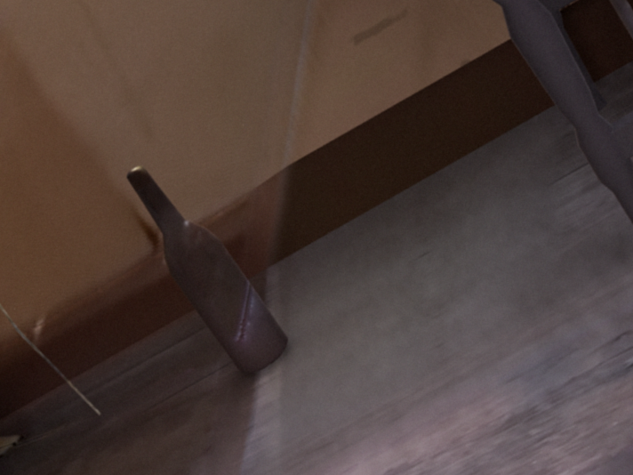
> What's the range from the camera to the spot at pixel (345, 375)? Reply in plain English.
The depth of the spot at pixel (345, 375) is 1.86 m.
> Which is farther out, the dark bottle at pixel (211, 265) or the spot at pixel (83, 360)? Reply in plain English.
When the dark bottle at pixel (211, 265) and the spot at pixel (83, 360) are compared by camera distance, the farther is the spot at pixel (83, 360).
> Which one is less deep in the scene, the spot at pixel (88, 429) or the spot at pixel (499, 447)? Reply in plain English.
In the comparison between the spot at pixel (88, 429) and the spot at pixel (499, 447), the closer to the camera is the spot at pixel (499, 447).
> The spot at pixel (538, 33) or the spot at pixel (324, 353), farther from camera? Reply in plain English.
Of the pair the spot at pixel (538, 33) and the spot at pixel (324, 353), the one farther out is the spot at pixel (324, 353).
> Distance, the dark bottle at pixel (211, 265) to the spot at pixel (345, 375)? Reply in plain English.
Taking depth into account, the dark bottle at pixel (211, 265) and the spot at pixel (345, 375) are 0.19 m apart.
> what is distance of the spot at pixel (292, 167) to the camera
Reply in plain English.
The spot at pixel (292, 167) lies at roughly 2.16 m from the camera.
